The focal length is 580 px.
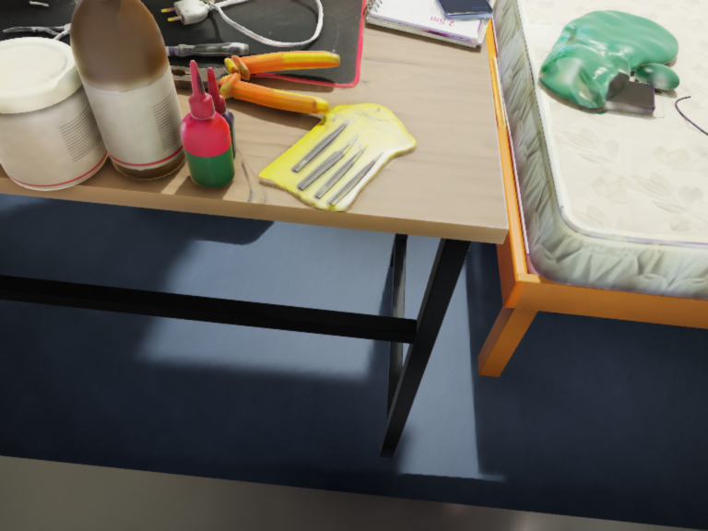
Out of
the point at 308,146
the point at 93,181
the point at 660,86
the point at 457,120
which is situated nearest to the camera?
the point at 93,181

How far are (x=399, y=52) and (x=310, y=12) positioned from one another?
151mm

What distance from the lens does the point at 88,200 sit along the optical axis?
24.18 inches

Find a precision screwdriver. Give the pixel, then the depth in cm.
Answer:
(215, 48), 73.3 cm

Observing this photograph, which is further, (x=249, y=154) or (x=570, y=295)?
(x=570, y=295)

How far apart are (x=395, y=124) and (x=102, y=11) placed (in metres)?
0.332

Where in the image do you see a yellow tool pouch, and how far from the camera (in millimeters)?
[343,130], 673 millimeters

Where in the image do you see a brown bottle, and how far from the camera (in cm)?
(140,86), 52.6 cm

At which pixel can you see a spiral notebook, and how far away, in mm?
[392, 15], 815 mm

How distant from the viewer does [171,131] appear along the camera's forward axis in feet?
1.909

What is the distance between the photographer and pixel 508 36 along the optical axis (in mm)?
1459

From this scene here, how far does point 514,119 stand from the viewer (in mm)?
1307

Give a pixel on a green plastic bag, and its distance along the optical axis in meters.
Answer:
(592, 61), 1.173 meters

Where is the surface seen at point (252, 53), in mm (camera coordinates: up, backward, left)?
(278, -757, 134)

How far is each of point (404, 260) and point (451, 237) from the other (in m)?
0.794

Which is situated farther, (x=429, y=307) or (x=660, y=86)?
(x=660, y=86)

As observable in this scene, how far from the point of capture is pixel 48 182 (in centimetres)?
57.9

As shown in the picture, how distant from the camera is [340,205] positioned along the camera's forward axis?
0.600 m

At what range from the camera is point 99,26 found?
486 millimetres

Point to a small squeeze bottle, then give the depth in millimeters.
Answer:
(211,149), 562 millimeters

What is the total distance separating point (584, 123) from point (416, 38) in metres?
0.491

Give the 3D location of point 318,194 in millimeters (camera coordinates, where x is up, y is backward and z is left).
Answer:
(74, -604, 37)

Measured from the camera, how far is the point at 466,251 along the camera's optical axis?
0.674 m
